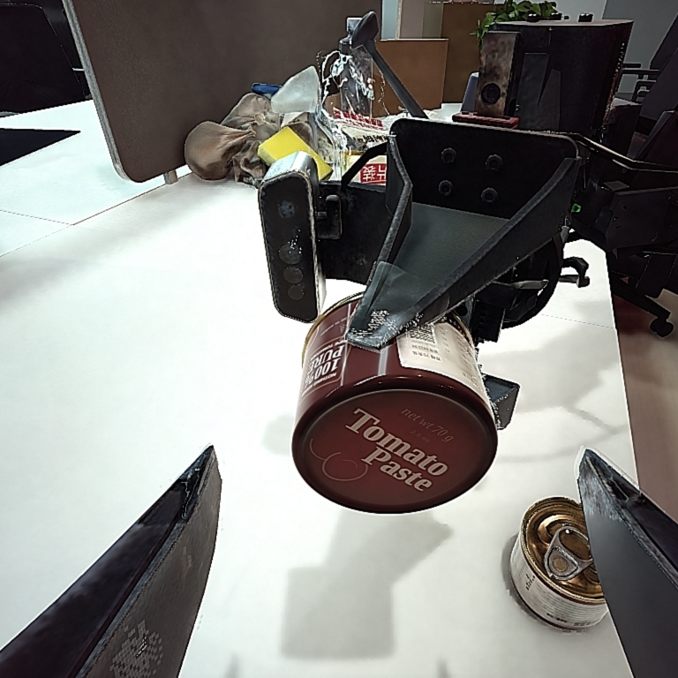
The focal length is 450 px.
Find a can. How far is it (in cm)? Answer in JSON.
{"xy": [361, 435], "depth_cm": 10.9}
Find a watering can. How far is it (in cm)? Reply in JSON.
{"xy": [362, 34], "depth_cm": 70.8}
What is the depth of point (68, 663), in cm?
6.4
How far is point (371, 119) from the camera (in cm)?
74.6
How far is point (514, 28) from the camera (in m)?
0.13
